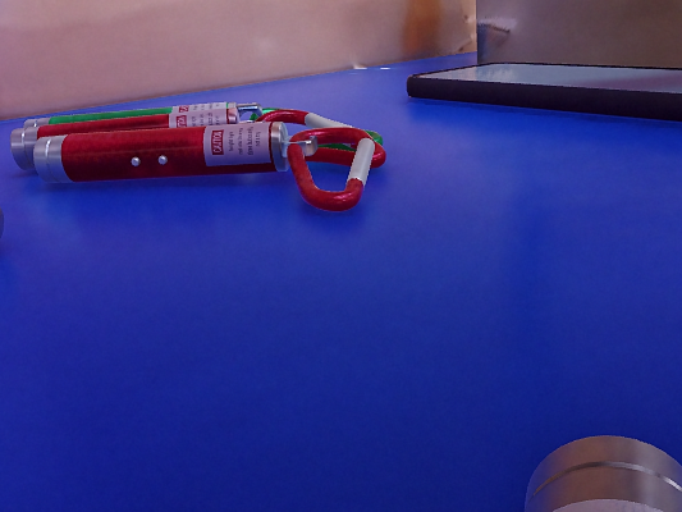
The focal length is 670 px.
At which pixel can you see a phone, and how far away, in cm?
(549, 92), 24.3 cm

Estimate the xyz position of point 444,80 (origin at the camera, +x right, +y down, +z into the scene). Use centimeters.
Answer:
(4.3, -7.4, 27.9)

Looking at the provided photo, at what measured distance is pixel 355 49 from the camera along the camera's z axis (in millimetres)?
448

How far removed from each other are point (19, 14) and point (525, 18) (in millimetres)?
274

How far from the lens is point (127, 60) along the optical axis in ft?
1.107

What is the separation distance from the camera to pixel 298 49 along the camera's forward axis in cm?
41.4

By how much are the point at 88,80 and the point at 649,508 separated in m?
0.334

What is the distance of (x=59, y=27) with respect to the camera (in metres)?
0.311

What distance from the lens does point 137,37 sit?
33.9cm

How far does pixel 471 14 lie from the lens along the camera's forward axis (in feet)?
1.743

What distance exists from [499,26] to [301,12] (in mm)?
123

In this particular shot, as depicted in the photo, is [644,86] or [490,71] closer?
[644,86]

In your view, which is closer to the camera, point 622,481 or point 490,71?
point 622,481

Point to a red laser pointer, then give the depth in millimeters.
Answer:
(237,151), 167 millimeters

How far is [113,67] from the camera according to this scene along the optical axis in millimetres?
333

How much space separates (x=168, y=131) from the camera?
0.563ft

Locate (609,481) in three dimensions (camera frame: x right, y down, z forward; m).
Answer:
(0.017, 0.014, 0.042)

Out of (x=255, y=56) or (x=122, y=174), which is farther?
(x=255, y=56)

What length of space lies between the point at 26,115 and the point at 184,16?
0.323 ft
